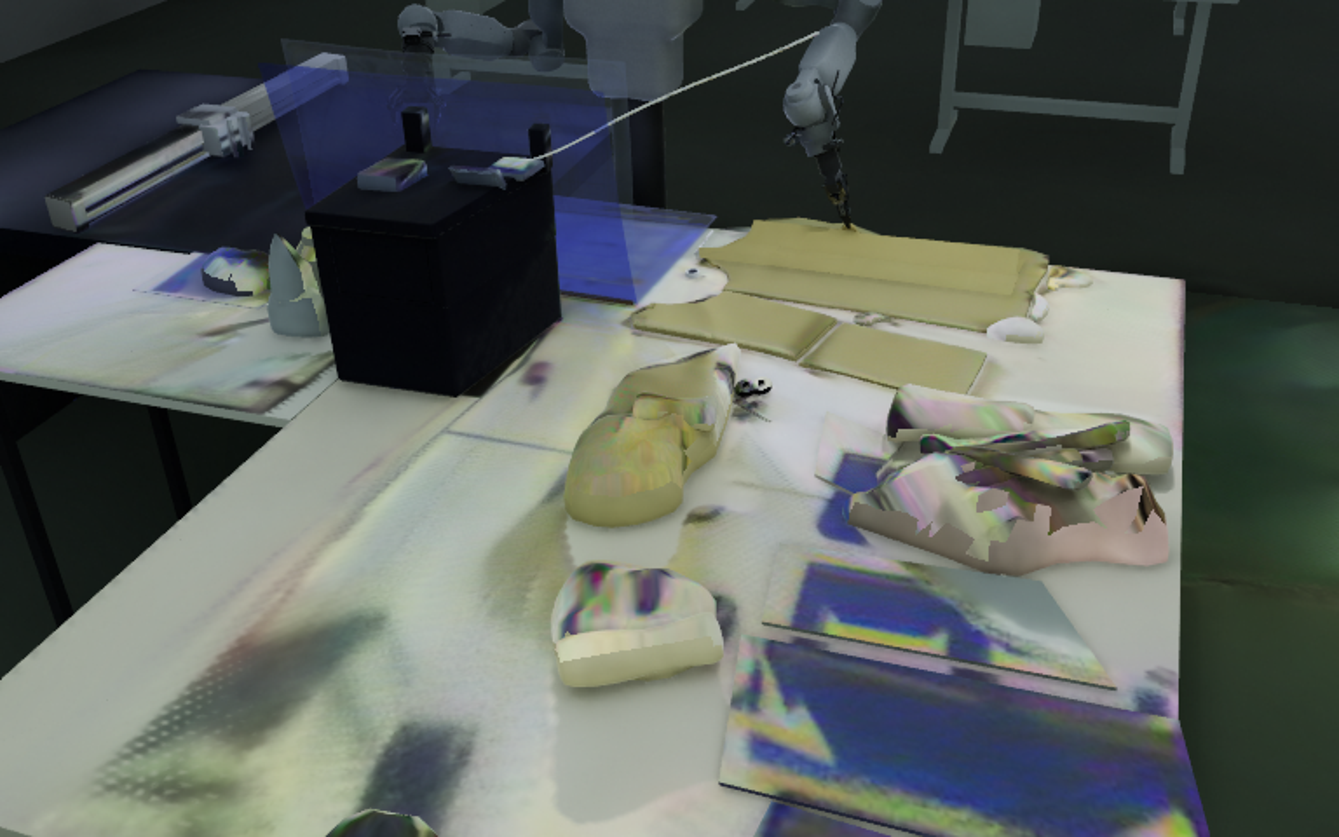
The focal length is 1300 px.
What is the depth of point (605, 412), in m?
2.285
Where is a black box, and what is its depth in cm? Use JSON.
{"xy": [387, 241], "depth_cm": 227.6}
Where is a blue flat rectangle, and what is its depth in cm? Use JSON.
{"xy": [842, 754], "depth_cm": 162.1}
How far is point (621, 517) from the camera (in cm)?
204.2
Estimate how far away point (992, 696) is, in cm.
170.1
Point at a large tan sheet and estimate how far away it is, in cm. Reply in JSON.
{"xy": [937, 257], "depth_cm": 284.8}
